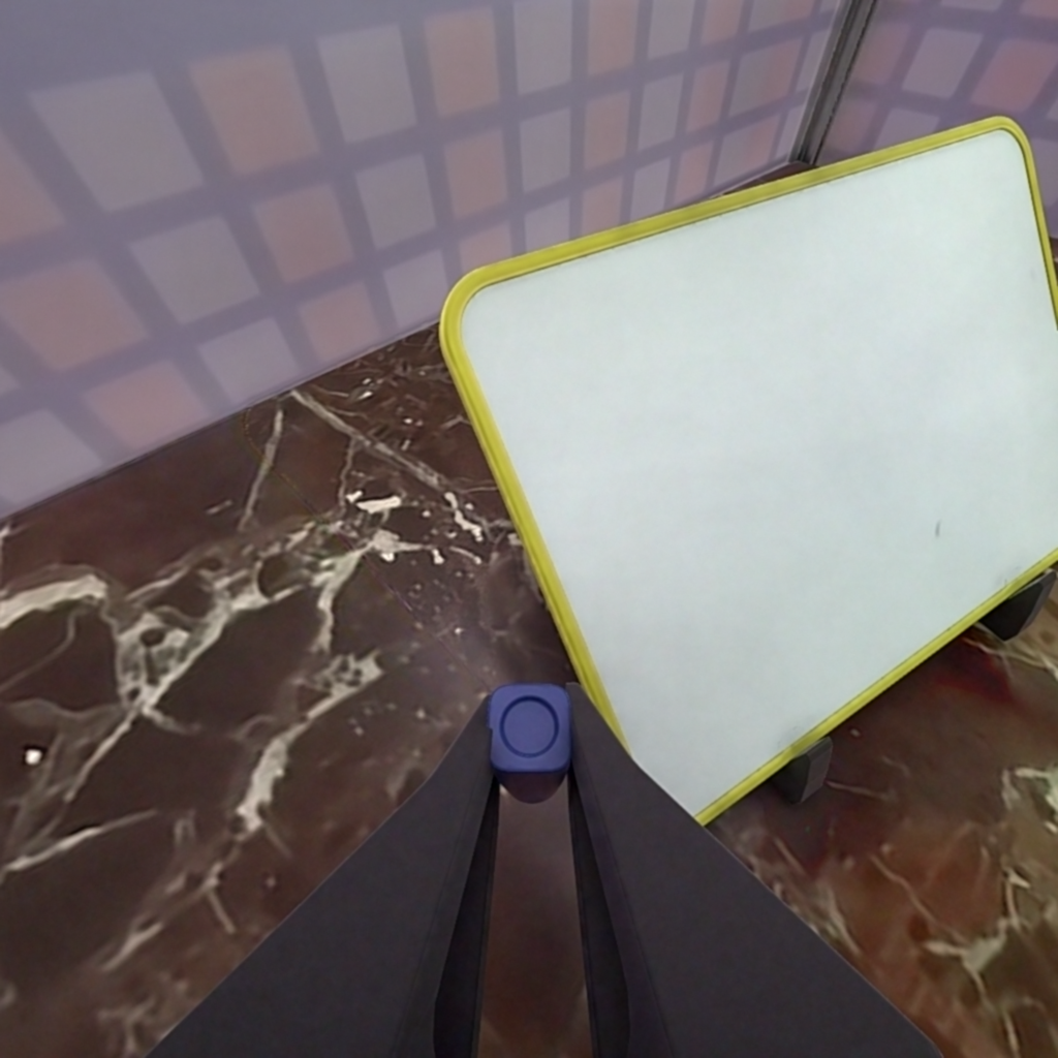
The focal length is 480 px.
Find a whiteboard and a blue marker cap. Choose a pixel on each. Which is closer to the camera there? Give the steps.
Whiteboard: at (658, 450), depth ≈ 17.1 cm
Blue marker cap: at (529, 715), depth ≈ 9.2 cm
Depths: 9.2 < 17.1
Answer: blue marker cap
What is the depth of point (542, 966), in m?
0.179
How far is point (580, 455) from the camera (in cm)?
16.1
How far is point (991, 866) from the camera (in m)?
0.193
